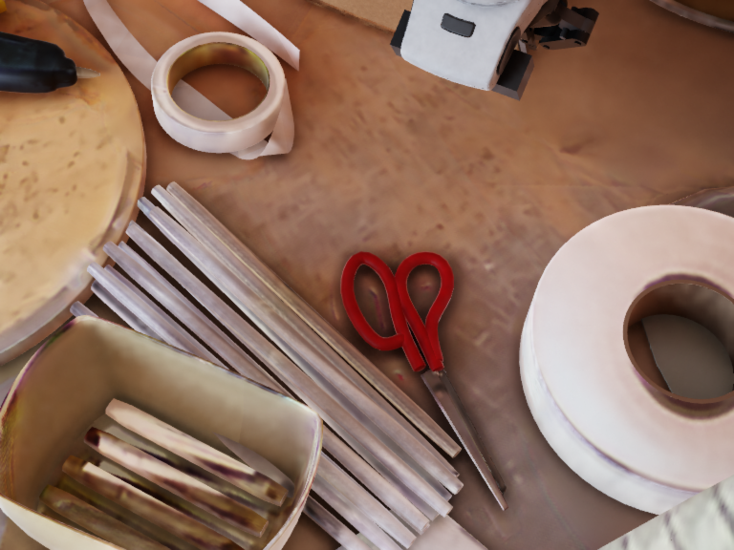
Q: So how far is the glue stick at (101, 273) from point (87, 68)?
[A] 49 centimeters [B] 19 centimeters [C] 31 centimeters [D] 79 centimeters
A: [B]
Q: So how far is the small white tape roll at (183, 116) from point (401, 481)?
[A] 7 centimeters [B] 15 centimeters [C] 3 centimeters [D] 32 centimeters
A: [D]
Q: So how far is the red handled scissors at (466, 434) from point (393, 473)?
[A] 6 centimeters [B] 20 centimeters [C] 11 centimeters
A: [A]
